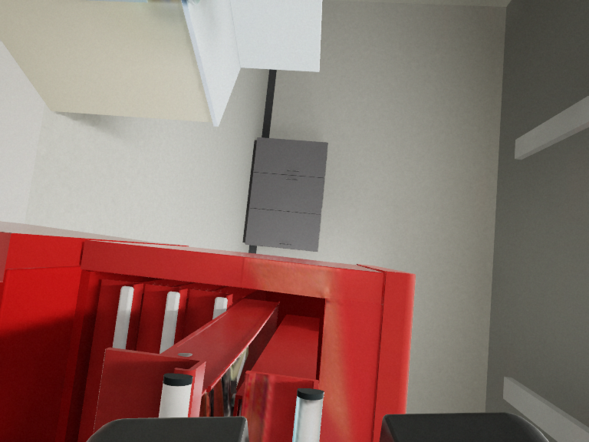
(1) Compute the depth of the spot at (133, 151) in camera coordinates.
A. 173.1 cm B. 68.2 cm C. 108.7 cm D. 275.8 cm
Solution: A
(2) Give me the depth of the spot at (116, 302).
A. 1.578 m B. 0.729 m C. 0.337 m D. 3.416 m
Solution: C
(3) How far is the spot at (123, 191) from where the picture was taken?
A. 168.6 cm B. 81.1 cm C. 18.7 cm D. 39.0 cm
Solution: A
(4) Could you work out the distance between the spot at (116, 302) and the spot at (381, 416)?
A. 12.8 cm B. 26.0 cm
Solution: B
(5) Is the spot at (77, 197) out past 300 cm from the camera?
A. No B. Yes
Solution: A
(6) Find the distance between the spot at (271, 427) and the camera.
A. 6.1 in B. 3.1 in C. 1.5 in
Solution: A
